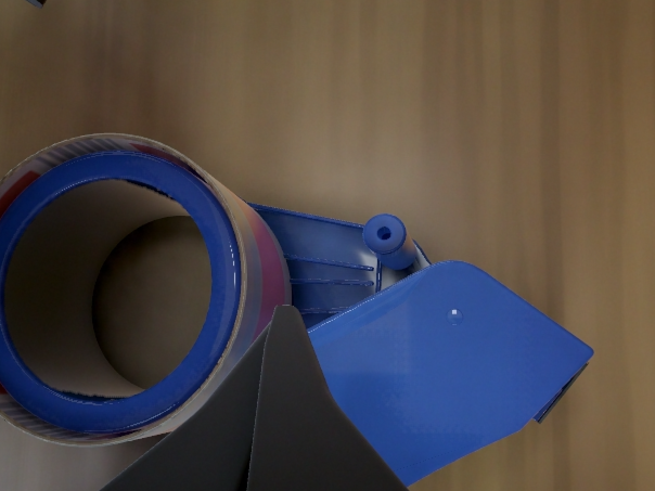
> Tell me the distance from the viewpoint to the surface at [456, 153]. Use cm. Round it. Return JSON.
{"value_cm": 21}
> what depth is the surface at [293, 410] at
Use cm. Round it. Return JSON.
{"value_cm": 7}
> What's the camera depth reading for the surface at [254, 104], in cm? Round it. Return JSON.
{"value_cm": 23}
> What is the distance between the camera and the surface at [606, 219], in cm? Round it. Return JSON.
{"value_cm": 20}
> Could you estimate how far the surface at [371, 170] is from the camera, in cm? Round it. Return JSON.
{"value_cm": 22}
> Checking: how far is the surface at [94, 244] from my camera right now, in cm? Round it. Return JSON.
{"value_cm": 22}
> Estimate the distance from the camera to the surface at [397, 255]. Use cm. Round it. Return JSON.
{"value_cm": 18}
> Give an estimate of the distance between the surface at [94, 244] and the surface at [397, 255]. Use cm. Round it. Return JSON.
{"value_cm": 10}
